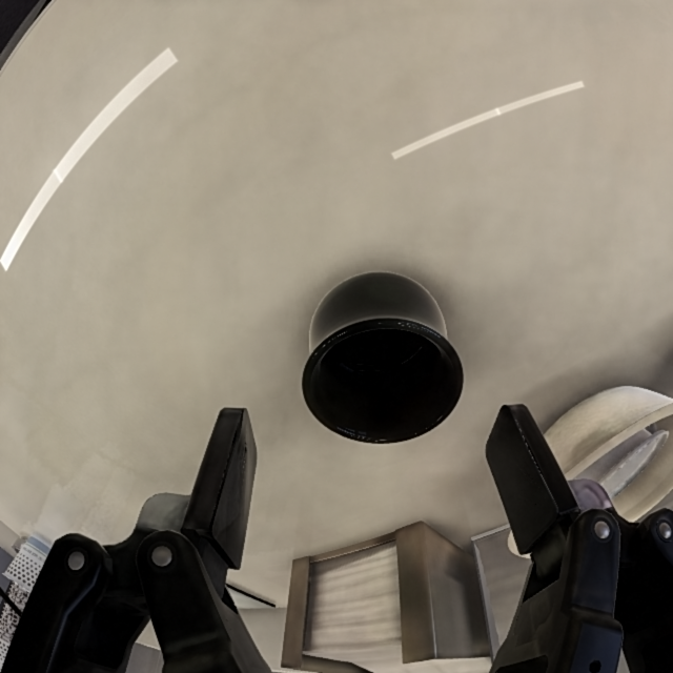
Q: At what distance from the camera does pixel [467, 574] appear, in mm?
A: About 243 mm.
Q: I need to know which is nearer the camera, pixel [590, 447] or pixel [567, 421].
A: Pixel [590, 447] is nearer the lens.
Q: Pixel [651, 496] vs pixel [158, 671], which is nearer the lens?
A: Pixel [651, 496] is the nearer one.
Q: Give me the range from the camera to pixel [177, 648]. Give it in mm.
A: 32 mm or so.
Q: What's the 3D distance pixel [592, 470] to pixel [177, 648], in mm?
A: Roughly 201 mm.
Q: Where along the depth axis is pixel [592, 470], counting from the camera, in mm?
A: Somewhere near 142 mm.
